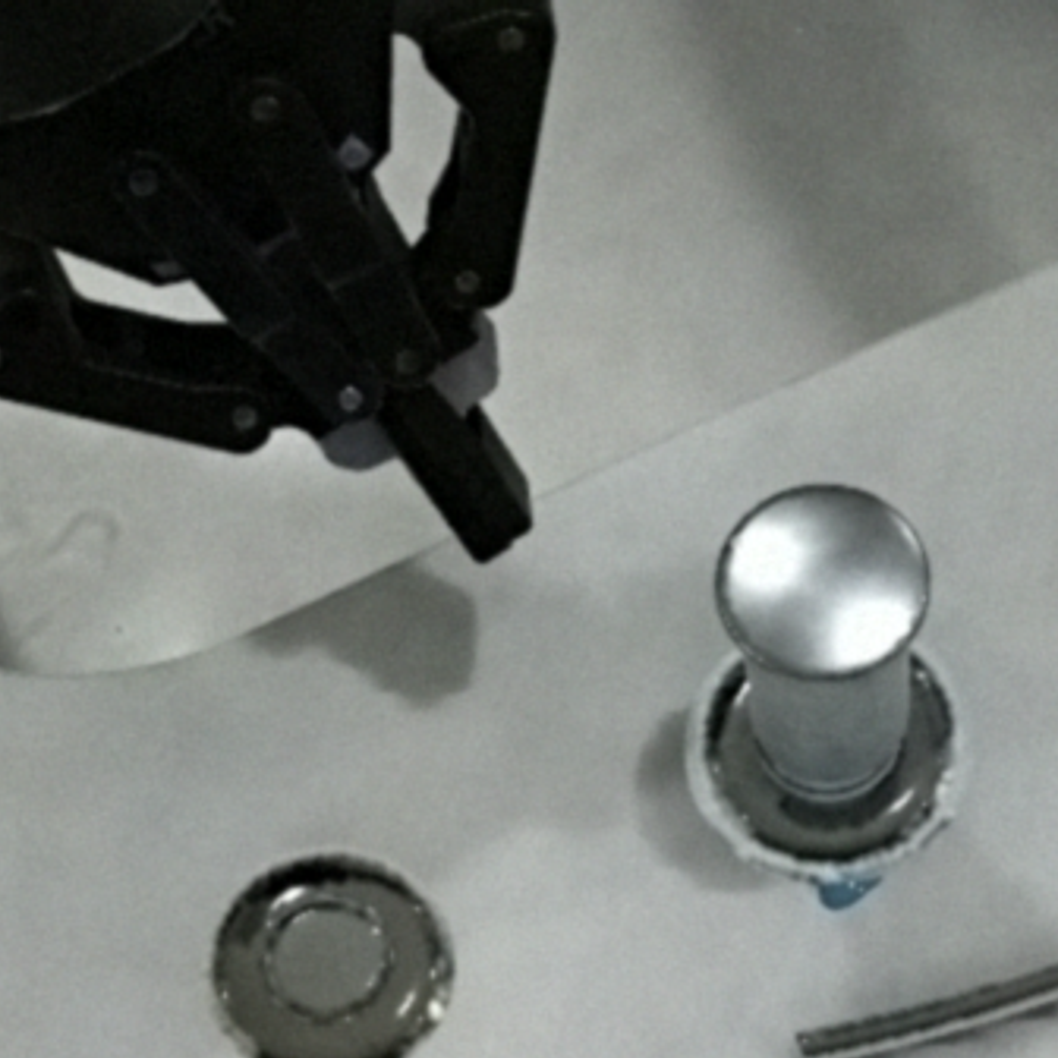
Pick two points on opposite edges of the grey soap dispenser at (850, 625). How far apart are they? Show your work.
True size ≈ 3.4 cm
Edges: (743, 657), (928, 602)
Size in pixels = √((928 - 743)² + (657 - 602)²) = 193 px
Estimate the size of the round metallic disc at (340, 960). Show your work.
True size ≈ 2.3 cm
Edges: (264, 960), (389, 960)
Size in pixels = 389 - 264 = 125 px
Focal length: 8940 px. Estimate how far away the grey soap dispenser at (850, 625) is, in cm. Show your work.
Depth = focal length × true size / size in pixels = 8940 × 3.4 / 193 = 157.5 cm
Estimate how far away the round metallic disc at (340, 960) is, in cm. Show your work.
Depth = focal length × true size / size in pixels = 8940 × 2.3 / 125 = 164.5 cm
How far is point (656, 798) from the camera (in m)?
1.644
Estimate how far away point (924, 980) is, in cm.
162.8
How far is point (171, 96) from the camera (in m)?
1.552
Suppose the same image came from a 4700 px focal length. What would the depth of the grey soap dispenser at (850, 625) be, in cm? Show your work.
Depth = focal length × true size / size in pixels = 4700 × 3.4 / 193 = 82.8 cm
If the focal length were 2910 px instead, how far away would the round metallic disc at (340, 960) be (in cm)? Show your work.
Depth = focal length × true size / size in pixels = 2910 × 2.3 / 125 = 53.5 cm
